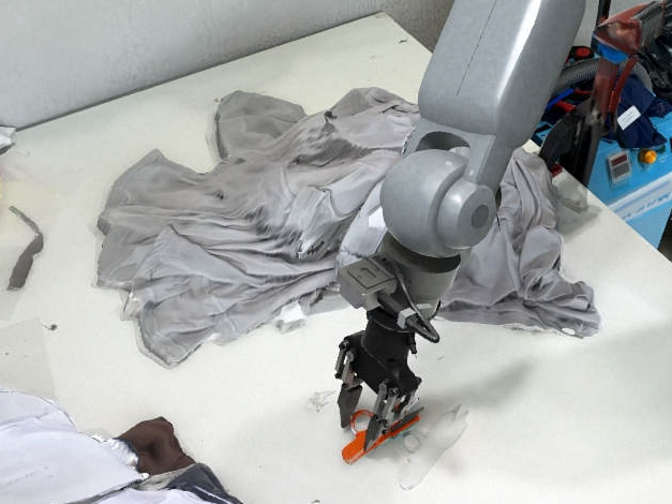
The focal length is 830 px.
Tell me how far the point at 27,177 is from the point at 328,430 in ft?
2.127

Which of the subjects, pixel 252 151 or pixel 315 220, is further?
pixel 252 151

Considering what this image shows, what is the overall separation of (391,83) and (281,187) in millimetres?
409

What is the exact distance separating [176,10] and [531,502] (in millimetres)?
946

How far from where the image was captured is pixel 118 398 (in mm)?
983

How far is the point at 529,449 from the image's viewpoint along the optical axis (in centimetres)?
91.1

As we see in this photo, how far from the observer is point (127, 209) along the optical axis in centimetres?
115.7

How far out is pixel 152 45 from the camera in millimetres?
1381

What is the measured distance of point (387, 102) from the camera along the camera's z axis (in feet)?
3.840

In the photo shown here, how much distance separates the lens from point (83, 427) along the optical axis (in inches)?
37.68

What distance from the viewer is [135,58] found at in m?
1.381

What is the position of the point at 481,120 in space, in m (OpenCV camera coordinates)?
(0.122, -0.110, 0.692)

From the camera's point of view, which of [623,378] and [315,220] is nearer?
[623,378]

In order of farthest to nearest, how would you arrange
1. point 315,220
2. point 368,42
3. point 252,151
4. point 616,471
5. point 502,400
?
point 368,42 → point 252,151 → point 315,220 → point 502,400 → point 616,471

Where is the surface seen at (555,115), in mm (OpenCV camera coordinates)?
(442, -275, 1664)

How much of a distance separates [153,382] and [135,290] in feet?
0.426

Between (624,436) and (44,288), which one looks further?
(44,288)

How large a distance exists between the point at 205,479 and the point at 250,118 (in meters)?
0.627

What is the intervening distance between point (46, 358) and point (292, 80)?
639 mm

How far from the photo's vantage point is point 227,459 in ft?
3.017

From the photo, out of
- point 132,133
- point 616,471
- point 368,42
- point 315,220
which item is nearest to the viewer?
point 616,471

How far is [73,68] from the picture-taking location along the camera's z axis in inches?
52.68

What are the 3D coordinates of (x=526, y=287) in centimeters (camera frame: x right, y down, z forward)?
(23.8, 4.5, 102.8)
